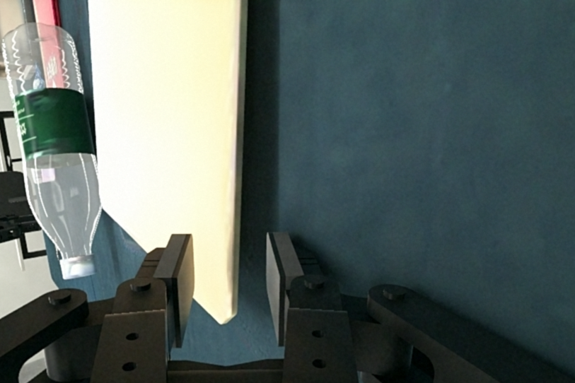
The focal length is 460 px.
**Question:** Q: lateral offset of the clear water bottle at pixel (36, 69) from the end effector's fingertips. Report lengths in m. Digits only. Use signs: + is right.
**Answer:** -0.168

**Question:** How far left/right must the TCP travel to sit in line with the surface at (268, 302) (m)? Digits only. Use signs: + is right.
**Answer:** 0.015

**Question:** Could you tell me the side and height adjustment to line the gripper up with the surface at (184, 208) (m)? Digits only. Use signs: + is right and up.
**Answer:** [-0.020, 0.005]

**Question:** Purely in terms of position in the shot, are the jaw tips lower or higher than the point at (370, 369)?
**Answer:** higher

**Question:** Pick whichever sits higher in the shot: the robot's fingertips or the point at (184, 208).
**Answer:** the point at (184, 208)

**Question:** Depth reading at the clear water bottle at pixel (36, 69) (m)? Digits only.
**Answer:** 0.392

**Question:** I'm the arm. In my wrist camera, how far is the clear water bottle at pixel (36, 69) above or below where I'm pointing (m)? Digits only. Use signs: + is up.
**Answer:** 0.059

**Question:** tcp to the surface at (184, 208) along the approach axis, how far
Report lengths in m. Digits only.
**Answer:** 0.050

